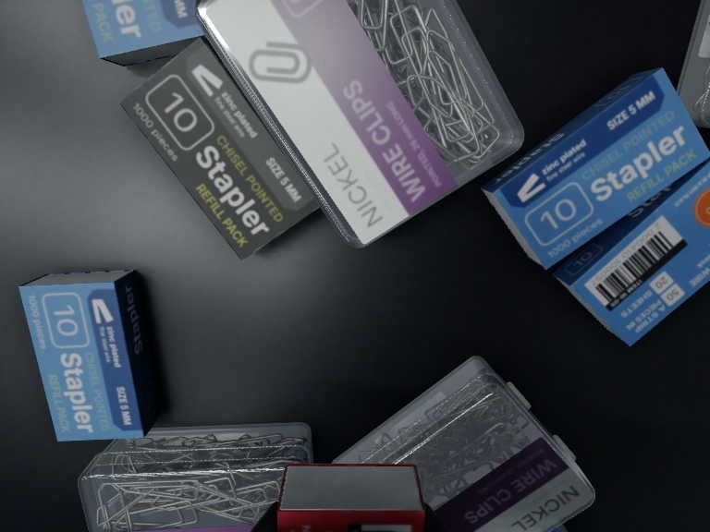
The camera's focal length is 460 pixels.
What's the z-distance of the blue staple box near column 84, row 333 from the camera?
Answer:
13.2 cm
To grab the blue staple box near column 84, row 333, do I steer left or right?
Answer:
left
in my own camera frame should I move up or down so I'm pointing straight at the blue staple box near column 84, row 333
Answer:
up
